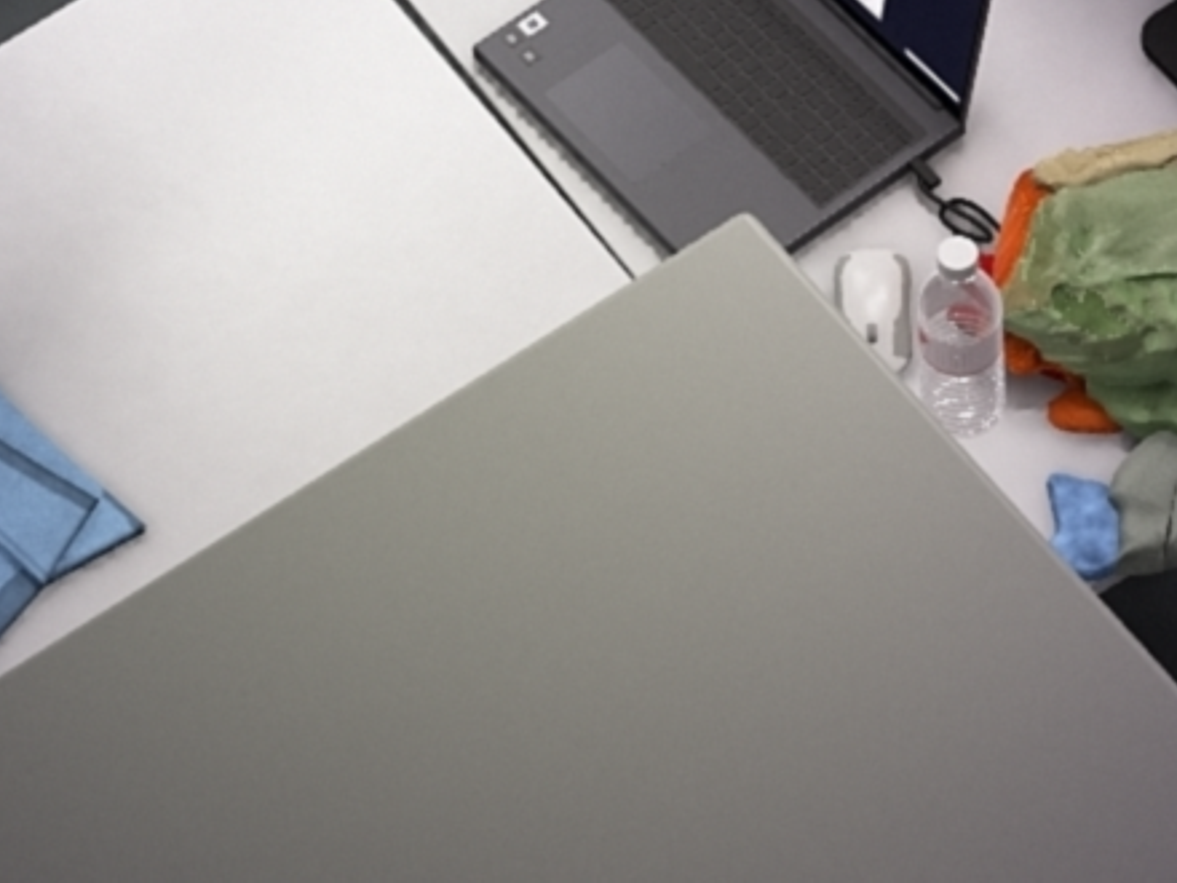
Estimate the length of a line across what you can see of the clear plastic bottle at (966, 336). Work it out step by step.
Real size: about 6.5 cm
Edge pixels: (917, 339), (1003, 335)
Size in the image = sqrt((1003 - 917)^2 + (339 - 335)^2) = 86 px
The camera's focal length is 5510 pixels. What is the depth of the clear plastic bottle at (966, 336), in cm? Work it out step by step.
Depth = focal length * real size / size in the image = 5510 * 6.5 / 86 = 416.5 cm
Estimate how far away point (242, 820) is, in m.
2.90
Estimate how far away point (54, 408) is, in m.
4.39
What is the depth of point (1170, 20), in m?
4.49
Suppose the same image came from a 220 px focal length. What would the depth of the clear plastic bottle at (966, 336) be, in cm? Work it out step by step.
Depth = focal length * real size / size in the image = 220 * 6.5 / 86 = 16.6 cm
